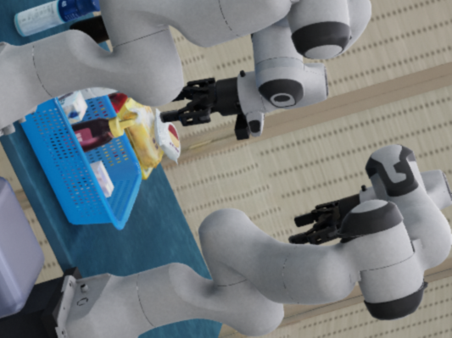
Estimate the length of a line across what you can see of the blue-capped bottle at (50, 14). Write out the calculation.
Physical size ≈ 13.4 cm
Opposite edges: (15, 26), (75, 6)
Size in pixels = √((75 − 15)² + (26 − 6)²) = 63 px
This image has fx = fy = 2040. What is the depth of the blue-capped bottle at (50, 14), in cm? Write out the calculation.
Depth = focal length × physical size ÷ size in pixels = 2040 × 13.4 ÷ 63 = 433.9 cm
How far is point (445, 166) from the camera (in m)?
4.972
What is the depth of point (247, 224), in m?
3.801
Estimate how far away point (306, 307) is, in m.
5.139
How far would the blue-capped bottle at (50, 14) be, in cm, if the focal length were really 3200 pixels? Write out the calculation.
Depth = focal length × physical size ÷ size in pixels = 3200 × 13.4 ÷ 63 = 680.6 cm
